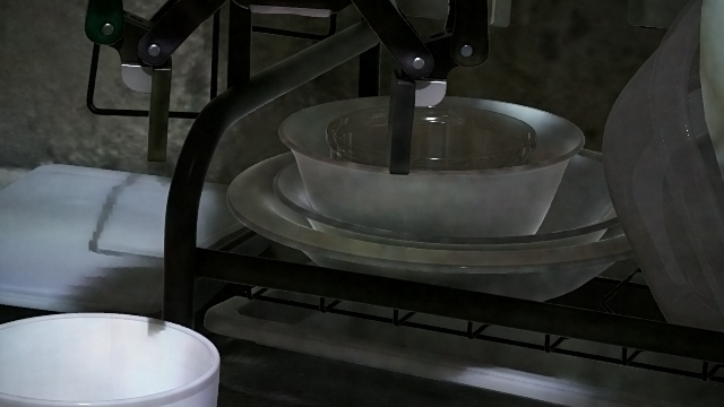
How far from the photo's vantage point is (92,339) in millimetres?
1077

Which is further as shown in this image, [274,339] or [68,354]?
[274,339]

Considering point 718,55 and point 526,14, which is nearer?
point 718,55

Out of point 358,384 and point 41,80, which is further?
point 41,80

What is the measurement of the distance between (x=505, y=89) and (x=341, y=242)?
0.299 meters

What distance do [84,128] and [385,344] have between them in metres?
0.433

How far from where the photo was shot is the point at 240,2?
3.139 feet

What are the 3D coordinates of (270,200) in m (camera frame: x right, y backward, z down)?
(-0.044, -1.247, -0.001)

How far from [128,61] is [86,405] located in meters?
0.132

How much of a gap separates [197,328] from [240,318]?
15.0 cm

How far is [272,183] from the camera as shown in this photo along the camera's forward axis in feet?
4.164

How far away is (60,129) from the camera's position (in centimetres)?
157.2

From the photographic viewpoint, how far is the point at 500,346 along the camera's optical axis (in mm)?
1254

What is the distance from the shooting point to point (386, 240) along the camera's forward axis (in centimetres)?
118.3

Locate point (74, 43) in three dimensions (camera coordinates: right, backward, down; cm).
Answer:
(-17.5, -155.3, -9.7)

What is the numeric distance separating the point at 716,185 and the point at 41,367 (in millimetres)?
317

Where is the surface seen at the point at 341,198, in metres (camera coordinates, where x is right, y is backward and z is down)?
(-0.010, -1.197, -0.002)

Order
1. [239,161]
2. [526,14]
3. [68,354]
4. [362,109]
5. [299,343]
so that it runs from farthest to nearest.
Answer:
1. [239,161]
2. [526,14]
3. [362,109]
4. [299,343]
5. [68,354]

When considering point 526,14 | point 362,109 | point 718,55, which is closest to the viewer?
point 718,55

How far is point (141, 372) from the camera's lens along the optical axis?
42.36 inches

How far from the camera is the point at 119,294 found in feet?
4.358

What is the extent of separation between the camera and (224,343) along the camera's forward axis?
4.333 ft

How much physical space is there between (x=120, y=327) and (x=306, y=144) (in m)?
0.210
